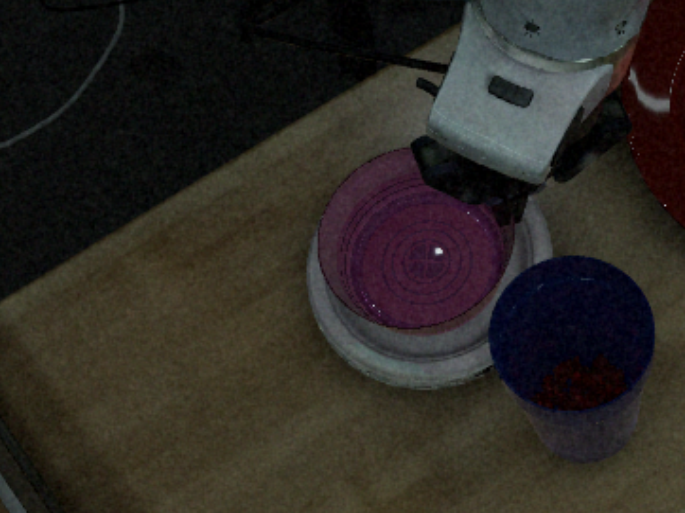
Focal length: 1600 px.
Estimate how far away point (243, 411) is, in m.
0.996
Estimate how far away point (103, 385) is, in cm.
100.9
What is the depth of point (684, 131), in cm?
104.2
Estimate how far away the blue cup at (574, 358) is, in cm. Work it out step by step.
True span ≈ 8.9 cm
Opposite edges: (514, 400), (649, 306)
Apparent span = √((649 − 514)² + (400 − 306)²) = 165 px
Depth = focal length × true span / apparent span = 1600 × 8.9 / 165 = 86.3 cm
